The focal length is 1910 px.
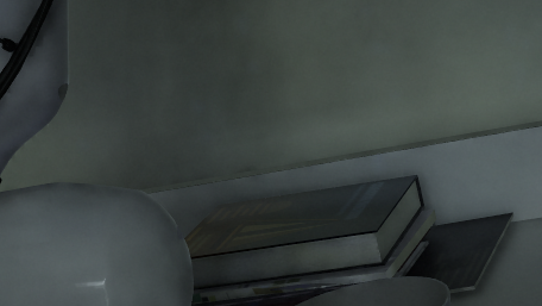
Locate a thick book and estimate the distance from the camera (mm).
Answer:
(231, 247), 1978 mm

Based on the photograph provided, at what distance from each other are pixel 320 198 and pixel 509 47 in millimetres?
263

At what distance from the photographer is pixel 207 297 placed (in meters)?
1.969

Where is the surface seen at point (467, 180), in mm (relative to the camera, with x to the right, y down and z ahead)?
(215, 30, 2081)

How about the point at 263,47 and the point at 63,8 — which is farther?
the point at 263,47

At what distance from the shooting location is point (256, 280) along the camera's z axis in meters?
1.964

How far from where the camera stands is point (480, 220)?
2.080m

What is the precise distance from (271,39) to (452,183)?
25.7 cm

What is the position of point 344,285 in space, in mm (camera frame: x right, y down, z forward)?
(73, 132, 1913)

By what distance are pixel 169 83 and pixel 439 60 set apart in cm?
31.9

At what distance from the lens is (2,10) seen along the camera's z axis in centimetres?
104.8

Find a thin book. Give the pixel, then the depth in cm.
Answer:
(407, 242), 197.7 cm

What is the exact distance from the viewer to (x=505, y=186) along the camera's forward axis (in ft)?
6.790

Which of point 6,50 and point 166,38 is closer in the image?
point 6,50

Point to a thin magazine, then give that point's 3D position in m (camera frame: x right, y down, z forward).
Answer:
[202, 305], at (-0.070, 0.156, 1.965)

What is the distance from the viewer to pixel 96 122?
7.295ft

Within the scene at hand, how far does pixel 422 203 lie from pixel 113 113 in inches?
15.08

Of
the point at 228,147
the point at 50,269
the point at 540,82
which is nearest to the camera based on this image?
the point at 50,269

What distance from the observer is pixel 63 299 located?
97.5cm

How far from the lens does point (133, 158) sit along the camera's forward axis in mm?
2223
